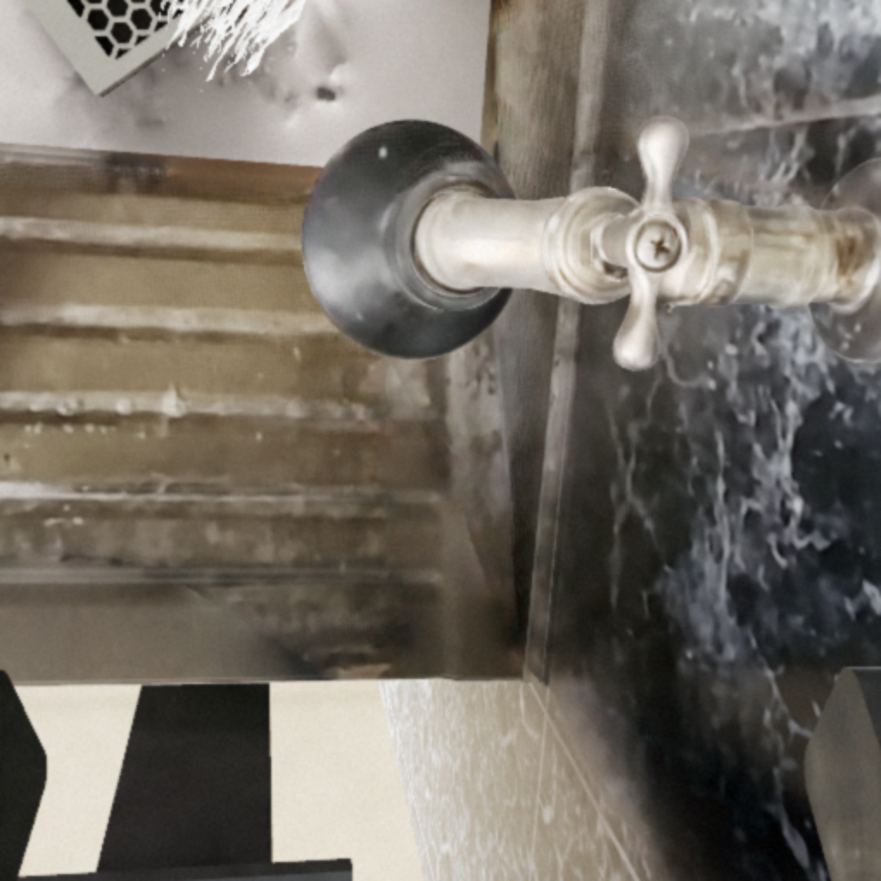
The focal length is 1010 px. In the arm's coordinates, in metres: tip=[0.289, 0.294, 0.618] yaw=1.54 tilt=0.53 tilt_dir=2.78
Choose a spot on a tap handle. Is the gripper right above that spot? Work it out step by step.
Tap handle: pixel (638, 235)
Spot straight below the gripper: (293, 270)
Gap right in the image ≈ 0.066 m
Gap up in the image ≈ 0.040 m
Image right, in the arm's axes = (cos(yaw), sin(yaw)) = (cos(1.54), sin(1.54)) = (0.031, 1.000)
Image up, in the arm's axes = (-sin(yaw), cos(yaw)) = (-1.000, 0.031)
Move = gap right × image right + gap up × image up = 0.066 × (0.031, 1.000) + 0.040 × (-1.000, 0.031) = (-0.038, 0.067) m
Target = tip + move = (0.289, 0.294) + (-0.038, 0.067) = (0.251, 0.361) m
Distance to move = √((-0.038)² + 0.067²) = 0.077 m
Lined up (within 0.02 m)? 0.077 ≥ 0.02, so no
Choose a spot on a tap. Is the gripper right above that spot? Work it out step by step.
Tap: pixel (401, 270)
Spot straight below the gripper: (293, 270)
Gap right in the image ≈ 0.021 m
Gap up in the image ≈ 0.028 m
Image right, in the arm's axes = (cos(yaw), sin(yaw)) = (cos(1.54), sin(1.54)) = (0.031, 1.000)
Image up, in the arm's axes = (-sin(yaw), cos(yaw)) = (-1.000, 0.031)
Move = gap right × image right + gap up × image up = 0.021 × (0.031, 1.000) + 0.028 × (-1.000, 0.031) = (-0.027, 0.022) m
Target = tip + move = (0.289, 0.294) + (-0.027, 0.022) = (0.262, 0.316) m
Distance to move = √((-0.027)² + 0.022²) = 0.035 m
Lined up (within 0.02 m)? 0.035 ≥ 0.02, so no
